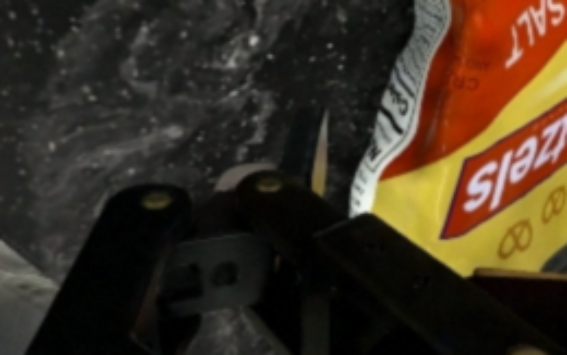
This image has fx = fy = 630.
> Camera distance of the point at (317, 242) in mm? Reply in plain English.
94 millimetres.
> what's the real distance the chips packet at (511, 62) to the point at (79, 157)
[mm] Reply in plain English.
Roughly 128 millimetres.
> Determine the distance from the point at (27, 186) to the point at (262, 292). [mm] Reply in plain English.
That's roughly 109 millimetres.
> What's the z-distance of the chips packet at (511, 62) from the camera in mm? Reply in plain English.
Depth: 152 millimetres.
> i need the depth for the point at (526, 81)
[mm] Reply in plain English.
Close to 159 millimetres.
